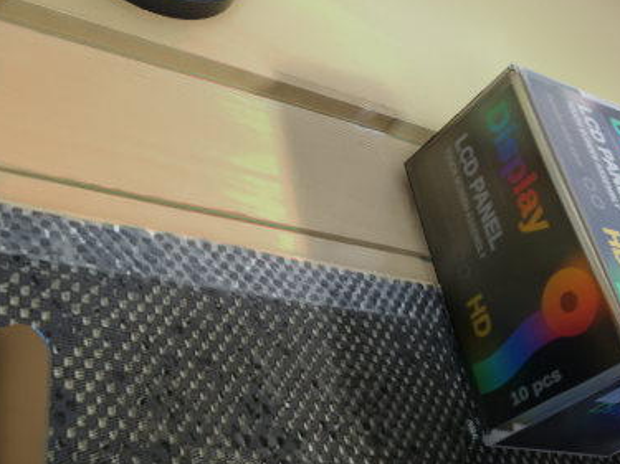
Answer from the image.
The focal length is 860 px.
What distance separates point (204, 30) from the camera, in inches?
Maybe 19.7 in.
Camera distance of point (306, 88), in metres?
Around 0.526 m.
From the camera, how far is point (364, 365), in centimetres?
The camera is 42.1 cm from point (364, 365).
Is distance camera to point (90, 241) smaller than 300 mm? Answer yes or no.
No.
